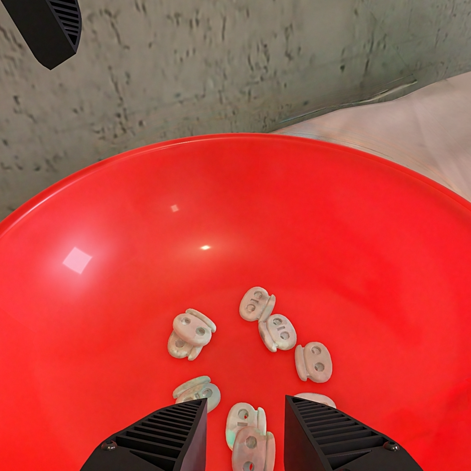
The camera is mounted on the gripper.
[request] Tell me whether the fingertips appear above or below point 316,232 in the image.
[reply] Below.
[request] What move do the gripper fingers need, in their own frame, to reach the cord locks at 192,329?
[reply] 3 cm to the left, 2 cm up, 9 cm forward.
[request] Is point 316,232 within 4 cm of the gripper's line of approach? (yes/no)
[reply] No.
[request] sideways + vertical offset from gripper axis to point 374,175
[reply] 8 cm to the right, 11 cm up.
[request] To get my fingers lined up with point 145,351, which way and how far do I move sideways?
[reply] 5 cm to the left.
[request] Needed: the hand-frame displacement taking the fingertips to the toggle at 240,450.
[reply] 0 cm to the left, 2 cm down, 4 cm forward.
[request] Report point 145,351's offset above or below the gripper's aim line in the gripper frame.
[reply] 1 cm up.
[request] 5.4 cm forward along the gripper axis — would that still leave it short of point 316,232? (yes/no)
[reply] Yes.
